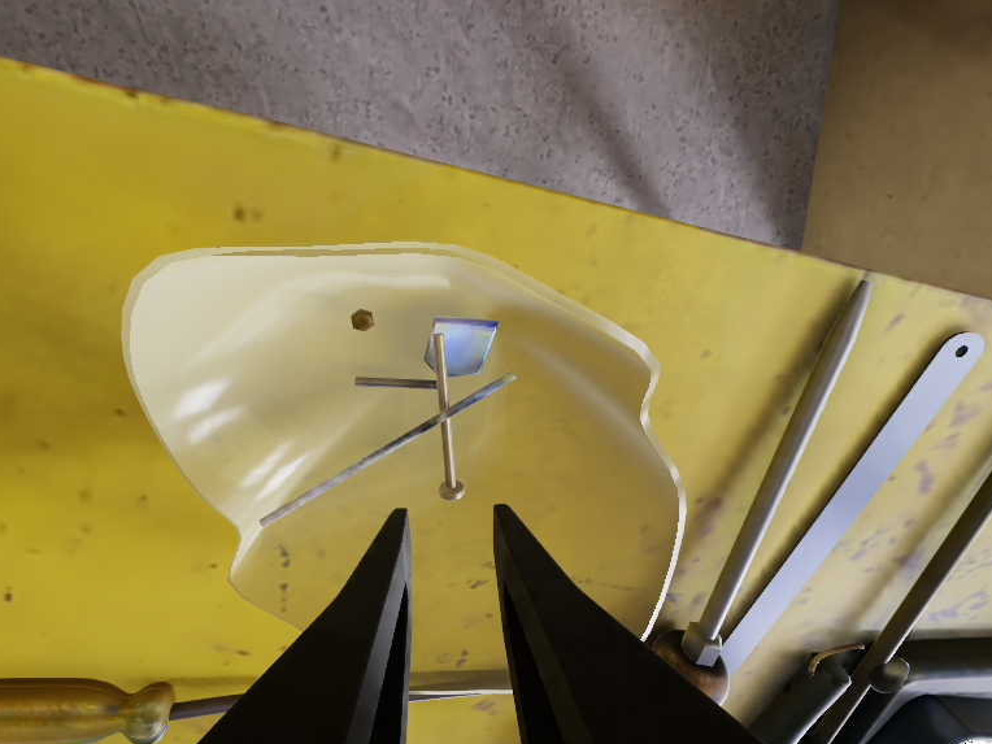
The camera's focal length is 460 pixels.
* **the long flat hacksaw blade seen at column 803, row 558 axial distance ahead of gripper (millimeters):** 41
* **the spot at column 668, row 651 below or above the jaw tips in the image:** below
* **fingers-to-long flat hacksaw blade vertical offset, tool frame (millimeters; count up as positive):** -57
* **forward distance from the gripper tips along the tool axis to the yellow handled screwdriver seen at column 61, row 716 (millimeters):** 6
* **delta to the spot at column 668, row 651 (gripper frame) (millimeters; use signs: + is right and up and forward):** 81, -86, 26
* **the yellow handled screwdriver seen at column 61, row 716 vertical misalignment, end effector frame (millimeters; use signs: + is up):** -87
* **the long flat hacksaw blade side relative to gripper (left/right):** right
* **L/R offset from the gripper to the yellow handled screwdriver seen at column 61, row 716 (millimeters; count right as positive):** -122
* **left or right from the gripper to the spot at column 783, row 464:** right
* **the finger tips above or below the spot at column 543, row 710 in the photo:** above
